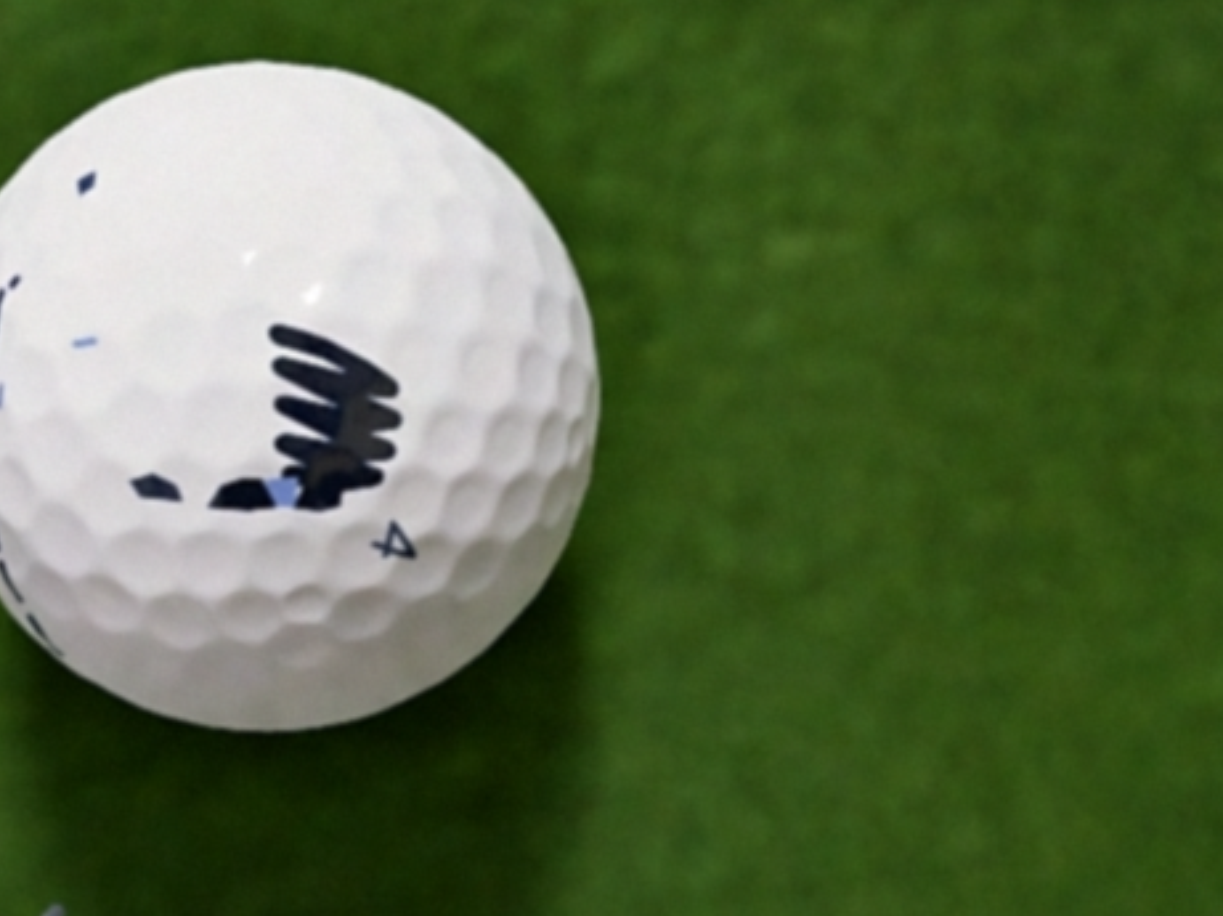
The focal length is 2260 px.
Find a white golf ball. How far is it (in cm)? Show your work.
Position in the image: (237, 290)
Opposite edges: (265, 63), (265, 730)
Size in the image = 730 − 63 = 667 px
Physical size ≈ 4.0 cm
Depth = focal length × physical size ÷ size in the image = 2260 × 4.0 ÷ 667 = 13.6 cm
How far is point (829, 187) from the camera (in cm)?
16.9
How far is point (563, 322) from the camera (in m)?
0.138
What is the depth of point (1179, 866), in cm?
16.6
